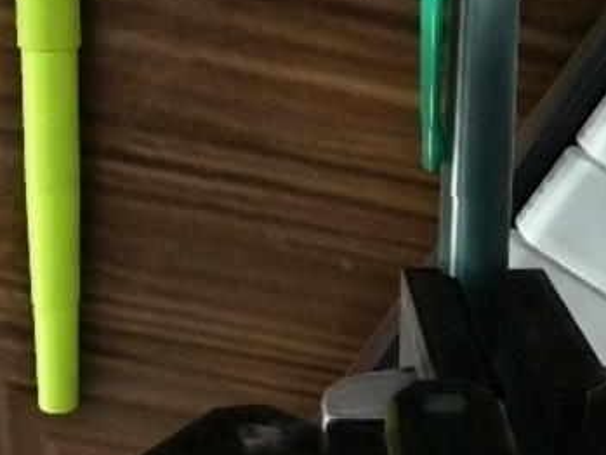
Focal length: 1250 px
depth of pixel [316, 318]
I'd say 27.2 centimetres.

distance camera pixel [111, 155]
I'd say 26.1 centimetres.

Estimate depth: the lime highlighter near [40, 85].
The lime highlighter near [40, 85] sits about 24.4 centimetres away.

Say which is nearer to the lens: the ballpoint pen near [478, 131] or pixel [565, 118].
The ballpoint pen near [478, 131].

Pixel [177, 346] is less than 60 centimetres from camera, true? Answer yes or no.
yes

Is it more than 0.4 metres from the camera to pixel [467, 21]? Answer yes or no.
no

